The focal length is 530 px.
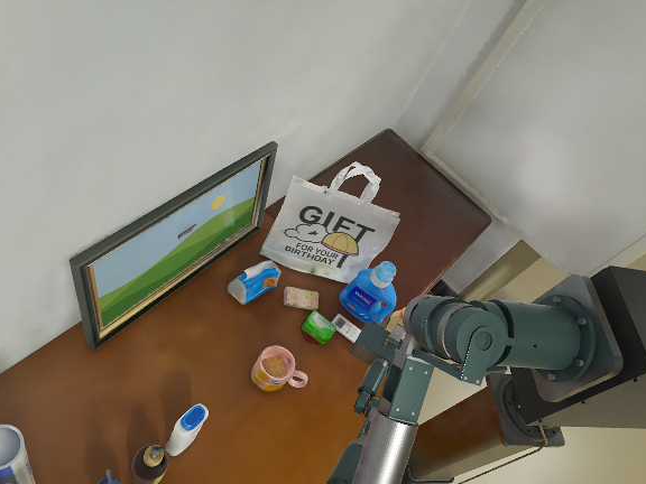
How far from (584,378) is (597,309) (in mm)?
98

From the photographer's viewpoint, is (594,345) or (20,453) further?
(20,453)

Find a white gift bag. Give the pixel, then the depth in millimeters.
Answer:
(317,234), 1559 millimeters

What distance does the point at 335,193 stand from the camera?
1.450 meters

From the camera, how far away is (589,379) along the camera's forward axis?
2.422 feet

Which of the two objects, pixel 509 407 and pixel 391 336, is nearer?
pixel 509 407

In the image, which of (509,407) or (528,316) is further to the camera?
(509,407)

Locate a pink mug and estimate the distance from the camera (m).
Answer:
(274, 385), 1.395 m

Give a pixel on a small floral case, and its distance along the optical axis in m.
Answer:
(293, 299), 1.596 m

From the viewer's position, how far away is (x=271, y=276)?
157.1cm

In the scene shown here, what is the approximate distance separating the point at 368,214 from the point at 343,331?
0.375 meters

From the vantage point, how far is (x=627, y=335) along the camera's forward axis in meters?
0.736

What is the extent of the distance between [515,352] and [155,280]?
98.1 cm

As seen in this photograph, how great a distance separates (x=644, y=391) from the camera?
30.52 inches

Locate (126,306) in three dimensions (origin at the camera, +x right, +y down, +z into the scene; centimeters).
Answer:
(-50.7, 16.6, 135.8)

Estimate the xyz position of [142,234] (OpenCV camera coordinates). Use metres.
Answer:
(-0.418, -0.017, 1.224)

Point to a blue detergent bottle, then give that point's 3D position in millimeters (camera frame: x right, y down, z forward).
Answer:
(365, 300), at (126, 177, 1594)

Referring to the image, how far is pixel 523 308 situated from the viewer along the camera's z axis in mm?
745

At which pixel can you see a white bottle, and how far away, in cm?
(182,438), 114.4 cm

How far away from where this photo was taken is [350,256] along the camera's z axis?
5.306 feet

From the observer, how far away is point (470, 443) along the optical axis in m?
1.178

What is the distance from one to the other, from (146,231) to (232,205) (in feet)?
1.059
